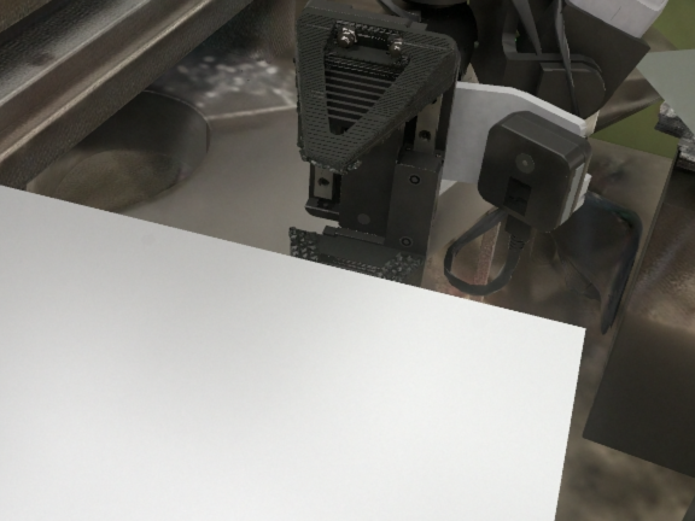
<question>What distance is the point at 342,472 from the camera at (centimetres)? Round it.</question>
<answer>29 centimetres</answer>
<question>Camera distance of the point at 23,470 (centimetres)? Round it.</question>
<answer>29 centimetres</answer>
<question>Could you figure out which of the point at 48,357 and the point at 537,133 is farther away?</question>
<answer>The point at 537,133</answer>
<question>Of the point at 349,188 and the point at 149,463, which is a longer way from the camera?</question>
<answer>The point at 349,188</answer>
<question>Please give distance of the point at 48,357 from the point at 149,463. (Unit: centimetres) Round it.</question>
<answer>6 centimetres</answer>
